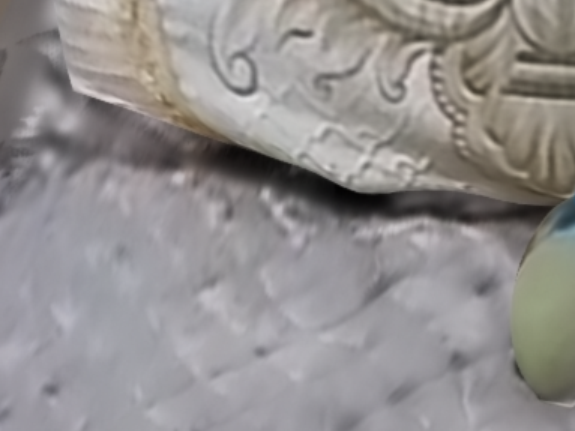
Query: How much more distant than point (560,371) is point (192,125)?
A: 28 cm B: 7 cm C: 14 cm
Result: C
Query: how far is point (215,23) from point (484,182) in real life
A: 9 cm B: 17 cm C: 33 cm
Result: B
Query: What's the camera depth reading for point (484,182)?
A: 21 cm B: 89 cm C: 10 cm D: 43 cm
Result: B
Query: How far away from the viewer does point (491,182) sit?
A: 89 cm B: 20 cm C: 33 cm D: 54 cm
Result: A
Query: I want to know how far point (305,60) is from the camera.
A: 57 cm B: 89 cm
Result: B
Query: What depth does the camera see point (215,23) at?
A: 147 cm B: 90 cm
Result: B
